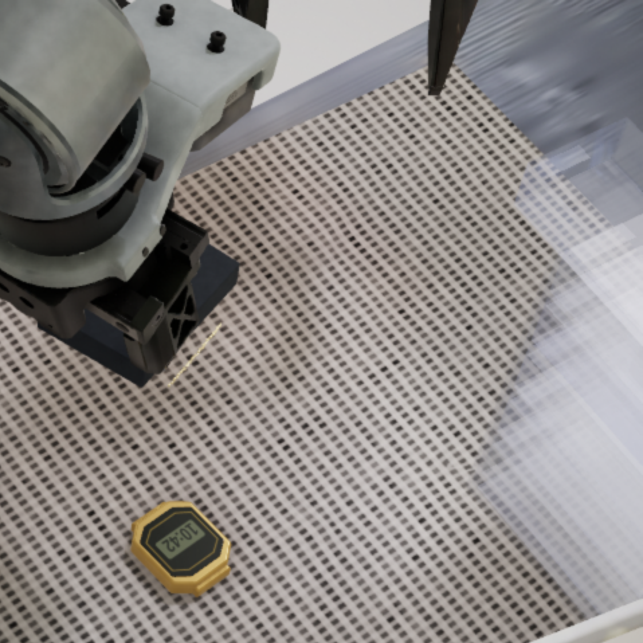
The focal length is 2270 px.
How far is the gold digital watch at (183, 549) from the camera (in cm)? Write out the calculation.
Physical size ≈ 4.0 cm
Endpoints: (146, 512), (217, 583)
Size in pixels = √((217 - 146)² + (583 - 512)²) = 100 px
Depth = focal length · physical size / size in pixels = 2270 · 4.0 / 100 = 90.8 cm
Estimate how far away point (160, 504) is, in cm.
89.9
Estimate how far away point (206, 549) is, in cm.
88.4
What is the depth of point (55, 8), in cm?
62.2
